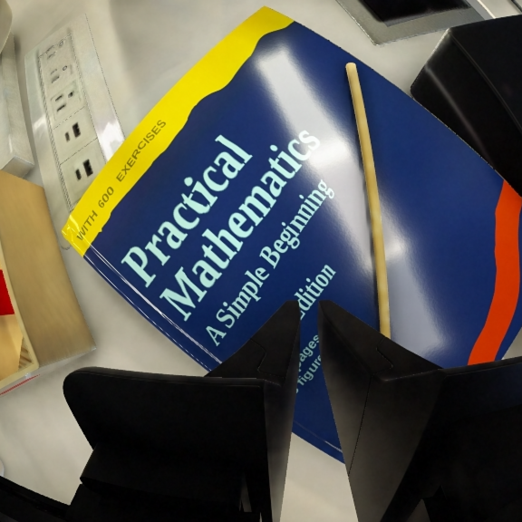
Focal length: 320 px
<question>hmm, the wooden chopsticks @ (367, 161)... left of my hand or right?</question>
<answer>Right.</answer>
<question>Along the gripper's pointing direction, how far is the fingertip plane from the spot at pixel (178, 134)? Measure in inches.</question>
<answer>2.7 inches.</answer>
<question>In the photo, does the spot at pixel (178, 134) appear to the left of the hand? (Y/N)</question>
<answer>Y.</answer>
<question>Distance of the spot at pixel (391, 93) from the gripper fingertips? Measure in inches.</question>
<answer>5.1 inches.</answer>
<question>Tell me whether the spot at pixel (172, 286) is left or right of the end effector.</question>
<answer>Left.</answer>
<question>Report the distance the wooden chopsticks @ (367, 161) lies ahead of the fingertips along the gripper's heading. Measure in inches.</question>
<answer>2.2 inches.</answer>
